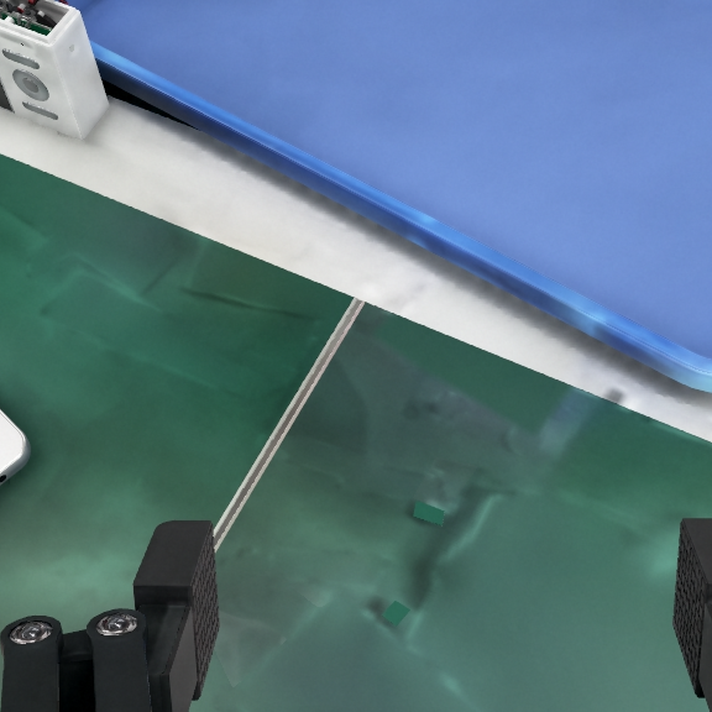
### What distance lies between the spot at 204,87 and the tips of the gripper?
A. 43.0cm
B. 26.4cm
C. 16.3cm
A

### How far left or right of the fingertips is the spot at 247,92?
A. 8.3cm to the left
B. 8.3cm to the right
A

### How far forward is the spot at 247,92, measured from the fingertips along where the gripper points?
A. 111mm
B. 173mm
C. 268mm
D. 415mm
D

